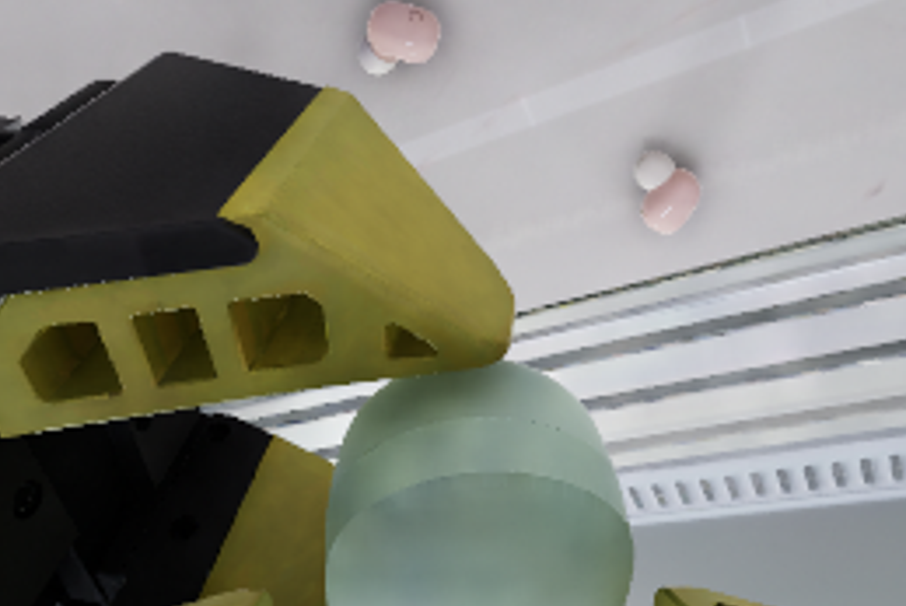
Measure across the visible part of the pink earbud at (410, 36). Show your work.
True span: about 2.3 cm
Opposite edges: (364, 36), (440, 36)
Span in pixels = 440 - 364 = 76 px
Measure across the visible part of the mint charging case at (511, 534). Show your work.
True span: about 3.7 cm
Opposite edges: (325, 534), (632, 534)
Span in pixels = 632 - 325 = 307 px
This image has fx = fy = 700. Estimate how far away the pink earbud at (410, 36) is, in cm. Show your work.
Depth = focal length * true span / span in pixels = 700 * 2.3 / 76 = 21.2 cm
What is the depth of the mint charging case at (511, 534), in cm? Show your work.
Depth = focal length * true span / span in pixels = 700 * 3.7 / 307 = 8.4 cm
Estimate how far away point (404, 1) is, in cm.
21.2
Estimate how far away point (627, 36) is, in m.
0.21
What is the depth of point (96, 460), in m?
0.14
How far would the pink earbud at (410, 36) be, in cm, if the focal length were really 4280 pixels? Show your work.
Depth = focal length * true span / span in pixels = 4280 * 2.3 / 76 = 129.5 cm
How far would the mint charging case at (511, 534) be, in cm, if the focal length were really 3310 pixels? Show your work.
Depth = focal length * true span / span in pixels = 3310 * 3.7 / 307 = 39.9 cm
